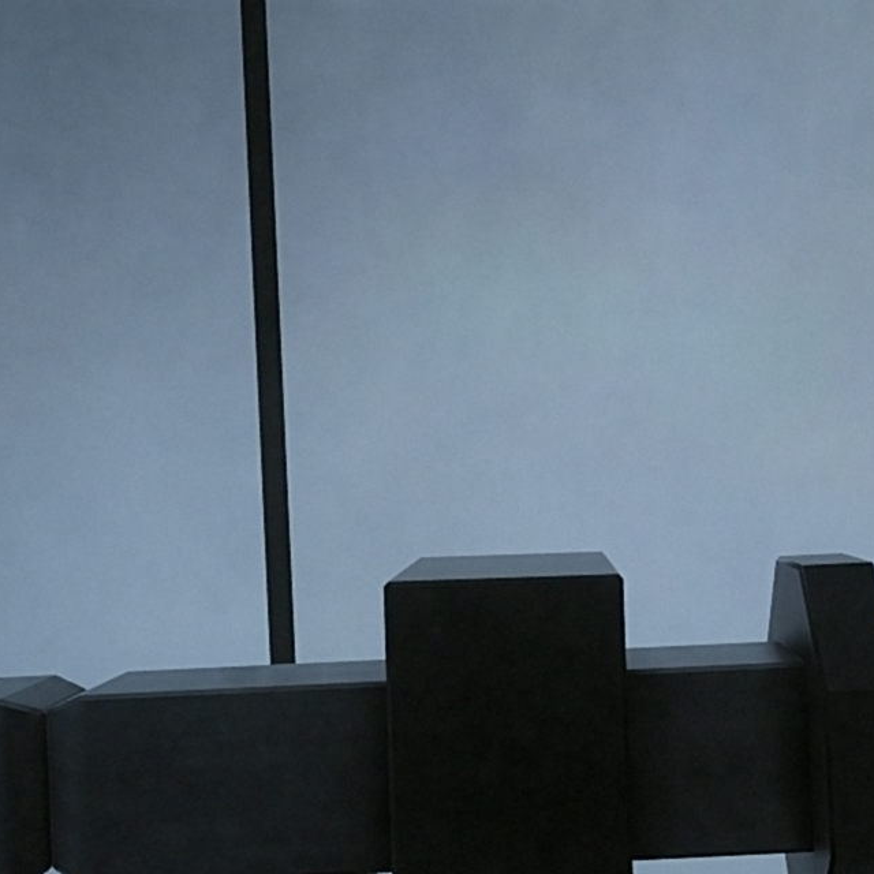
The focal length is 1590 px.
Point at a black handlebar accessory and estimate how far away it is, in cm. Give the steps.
Pixel: (549, 729)
Edges: (387, 719), (627, 712)
Apparent size = √((627 − 387)² + (719 − 712)²) = 240 px
Physical size ≈ 1.4 cm
Distance = focal length × physical size / apparent size = 1590 × 1.4 / 240 = 9.3 cm
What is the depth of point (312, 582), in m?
0.238
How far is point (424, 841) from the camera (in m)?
0.092
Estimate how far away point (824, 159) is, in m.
0.294
